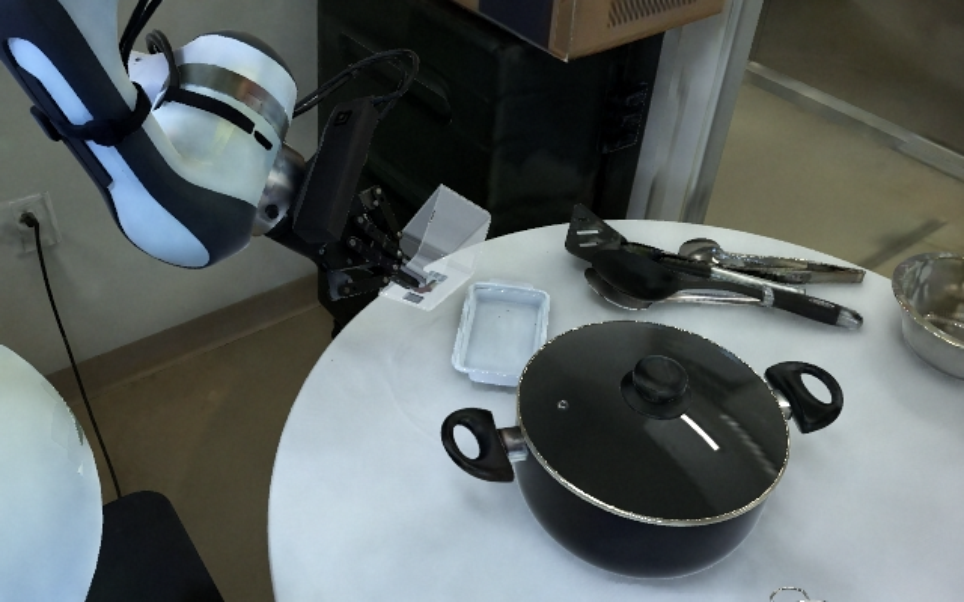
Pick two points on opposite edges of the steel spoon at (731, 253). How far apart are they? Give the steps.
Physical size ≈ 16.2 cm
Endpoints: (681, 245), (805, 267)
Size in the image = √((805 - 681)² + (267 - 245)²) = 126 px
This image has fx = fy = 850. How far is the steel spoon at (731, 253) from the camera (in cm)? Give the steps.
Distance = focal length × physical size / size in the image = 850 × 16.2 / 126 = 109.3 cm
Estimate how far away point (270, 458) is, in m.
1.765
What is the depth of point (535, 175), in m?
1.364
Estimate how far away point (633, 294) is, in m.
1.060
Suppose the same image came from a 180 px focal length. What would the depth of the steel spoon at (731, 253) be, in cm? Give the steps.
Distance = focal length × physical size / size in the image = 180 × 16.2 / 126 = 23.1 cm
